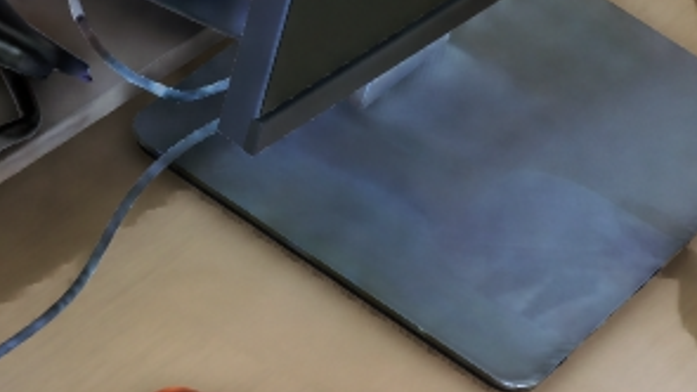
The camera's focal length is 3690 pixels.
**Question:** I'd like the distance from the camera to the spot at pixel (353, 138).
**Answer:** 1.55 metres.

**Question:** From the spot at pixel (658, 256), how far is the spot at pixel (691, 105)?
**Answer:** 0.11 metres.

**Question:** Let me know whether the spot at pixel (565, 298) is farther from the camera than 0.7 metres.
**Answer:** Yes.

